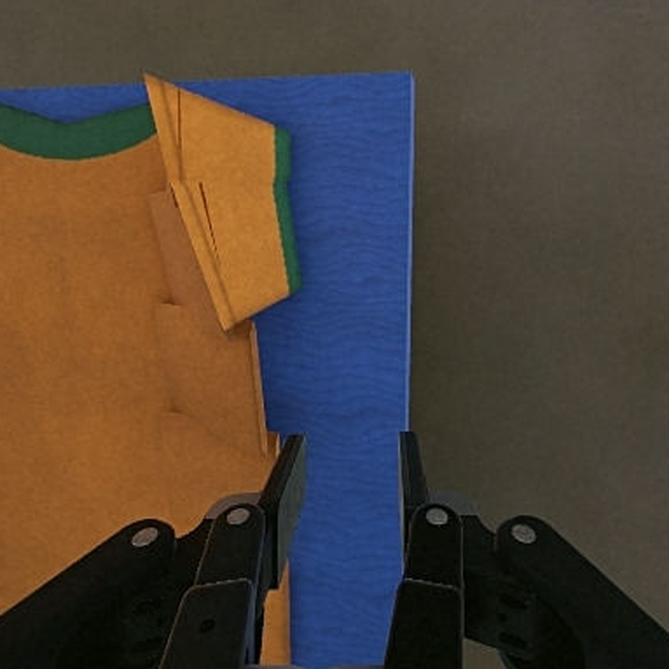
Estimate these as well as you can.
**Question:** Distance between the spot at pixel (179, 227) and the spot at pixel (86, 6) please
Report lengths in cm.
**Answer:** Approx. 29.7 centimetres

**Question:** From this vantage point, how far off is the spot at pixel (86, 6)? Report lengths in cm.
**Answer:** Approx. 32.4 centimetres

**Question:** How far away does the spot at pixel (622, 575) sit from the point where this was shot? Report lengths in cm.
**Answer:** Approx. 33.4 centimetres

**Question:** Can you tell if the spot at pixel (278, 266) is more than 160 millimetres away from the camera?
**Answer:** Yep

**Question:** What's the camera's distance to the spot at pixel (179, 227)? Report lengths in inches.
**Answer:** Approx. 8.6 inches

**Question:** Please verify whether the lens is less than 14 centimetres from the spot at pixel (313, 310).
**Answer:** Nope

